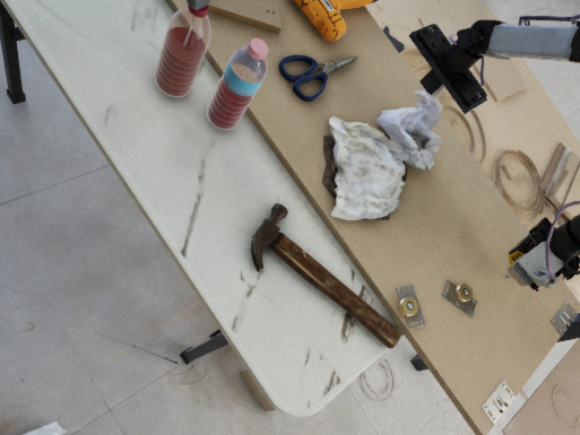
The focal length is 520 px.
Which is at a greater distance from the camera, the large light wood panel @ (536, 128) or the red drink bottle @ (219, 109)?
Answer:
the large light wood panel
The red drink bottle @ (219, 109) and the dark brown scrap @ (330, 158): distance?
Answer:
20.9 cm
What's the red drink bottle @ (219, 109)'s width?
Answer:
5.1 cm
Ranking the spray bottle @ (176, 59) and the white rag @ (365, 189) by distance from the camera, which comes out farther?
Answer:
the white rag
